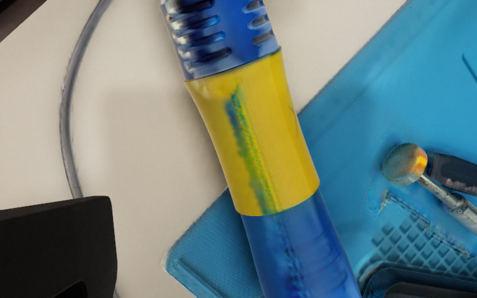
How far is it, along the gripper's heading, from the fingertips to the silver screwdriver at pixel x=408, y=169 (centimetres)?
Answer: Approximately 13.5 cm.
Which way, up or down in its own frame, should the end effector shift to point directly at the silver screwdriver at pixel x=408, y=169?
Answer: Down.
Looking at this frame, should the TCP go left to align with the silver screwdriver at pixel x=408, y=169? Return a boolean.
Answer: False
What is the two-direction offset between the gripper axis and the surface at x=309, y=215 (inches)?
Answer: 0.7 in to the right / 1.9 in down.
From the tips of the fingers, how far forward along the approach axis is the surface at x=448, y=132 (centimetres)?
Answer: Approximately 16.8 cm.
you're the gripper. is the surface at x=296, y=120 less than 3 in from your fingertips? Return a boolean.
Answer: False
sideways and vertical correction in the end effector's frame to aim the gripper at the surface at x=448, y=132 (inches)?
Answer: 3.9 in to the right / 1.4 in down.
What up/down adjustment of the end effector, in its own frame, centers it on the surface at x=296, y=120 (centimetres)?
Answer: 1.3 cm down.
